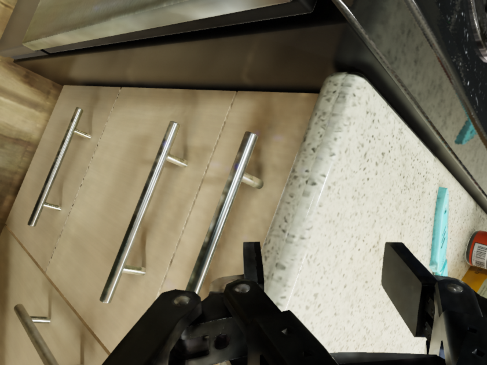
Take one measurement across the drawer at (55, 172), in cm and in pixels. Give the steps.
Physical size ≈ 31.4 cm
Edges: (25, 247), (91, 86)
Size in pixels = √((91 - 25)² + (247 - 86)²) = 174 px
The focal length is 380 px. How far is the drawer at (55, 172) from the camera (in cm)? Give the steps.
Depth = focal length × physical size / size in pixels = 380 × 31.4 / 174 = 68.6 cm
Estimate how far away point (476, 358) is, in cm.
8.4
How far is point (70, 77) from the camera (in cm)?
76.1
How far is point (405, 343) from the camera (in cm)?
43.4
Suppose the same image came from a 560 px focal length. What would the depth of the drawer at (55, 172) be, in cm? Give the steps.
Depth = focal length × physical size / size in pixels = 560 × 31.4 / 174 = 101.1 cm
